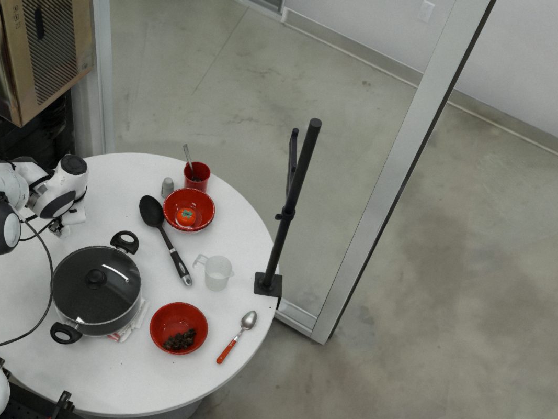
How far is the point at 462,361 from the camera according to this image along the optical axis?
292.0 centimetres

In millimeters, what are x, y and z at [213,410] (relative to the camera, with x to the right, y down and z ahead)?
(-246, 758, 2623)

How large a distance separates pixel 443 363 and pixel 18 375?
1.746m

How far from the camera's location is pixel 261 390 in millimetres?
2701

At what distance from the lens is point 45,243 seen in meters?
2.095

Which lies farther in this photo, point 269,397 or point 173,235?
point 269,397

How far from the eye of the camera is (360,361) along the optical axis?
111.97 inches

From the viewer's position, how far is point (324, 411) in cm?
269.4

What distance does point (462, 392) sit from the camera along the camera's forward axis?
2837mm

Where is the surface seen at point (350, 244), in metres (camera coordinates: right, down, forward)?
(0.236, 0.117, 2.328)

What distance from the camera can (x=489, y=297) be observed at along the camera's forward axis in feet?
10.285

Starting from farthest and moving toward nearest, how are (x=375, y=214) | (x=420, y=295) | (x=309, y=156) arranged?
(x=420, y=295)
(x=375, y=214)
(x=309, y=156)

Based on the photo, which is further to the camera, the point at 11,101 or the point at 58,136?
the point at 58,136

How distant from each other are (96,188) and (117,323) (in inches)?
21.47

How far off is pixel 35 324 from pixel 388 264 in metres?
1.692

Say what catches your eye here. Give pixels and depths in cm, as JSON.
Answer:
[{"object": "glass pot lid", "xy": [98, 277], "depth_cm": 186.6}, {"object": "red-handled spoon", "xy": [246, 320], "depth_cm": 204.6}, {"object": "black pot", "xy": [71, 328], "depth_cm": 183.2}, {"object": "clear measuring cup", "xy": [219, 265], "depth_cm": 210.7}, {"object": "red bowl", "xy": [181, 322], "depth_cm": 200.8}, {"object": "black serving spoon", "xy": [147, 205], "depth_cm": 221.5}]

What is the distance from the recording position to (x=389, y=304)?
3.029 metres

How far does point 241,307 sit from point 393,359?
1.039 meters
